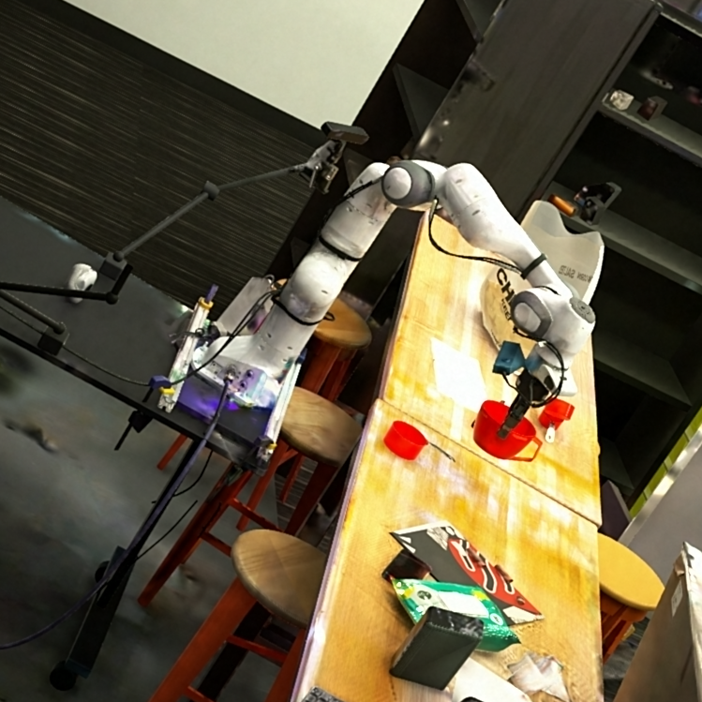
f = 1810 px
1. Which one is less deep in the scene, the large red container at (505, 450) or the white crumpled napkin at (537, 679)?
The white crumpled napkin.
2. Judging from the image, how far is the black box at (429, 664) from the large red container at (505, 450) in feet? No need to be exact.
3 ft.
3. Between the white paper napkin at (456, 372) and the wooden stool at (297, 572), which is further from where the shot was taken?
The white paper napkin.
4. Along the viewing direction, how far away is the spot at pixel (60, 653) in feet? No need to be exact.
14 ft.
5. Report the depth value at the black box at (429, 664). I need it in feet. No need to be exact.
10 ft.
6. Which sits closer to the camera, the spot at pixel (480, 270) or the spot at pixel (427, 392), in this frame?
The spot at pixel (427, 392).
